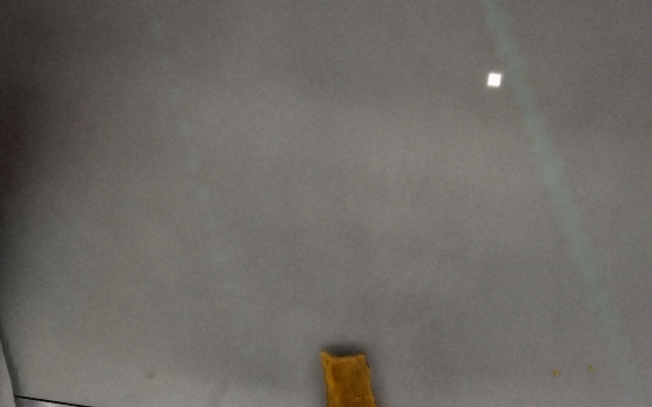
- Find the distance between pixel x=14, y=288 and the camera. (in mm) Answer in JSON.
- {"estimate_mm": 154}
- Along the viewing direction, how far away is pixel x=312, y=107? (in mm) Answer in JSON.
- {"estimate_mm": 153}
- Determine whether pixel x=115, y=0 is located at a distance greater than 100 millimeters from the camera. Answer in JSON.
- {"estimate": true}
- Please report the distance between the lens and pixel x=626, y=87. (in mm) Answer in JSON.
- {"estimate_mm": 143}
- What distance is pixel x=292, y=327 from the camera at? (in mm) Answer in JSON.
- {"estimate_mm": 142}
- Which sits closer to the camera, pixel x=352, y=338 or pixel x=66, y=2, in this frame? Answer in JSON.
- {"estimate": "pixel x=352, y=338"}
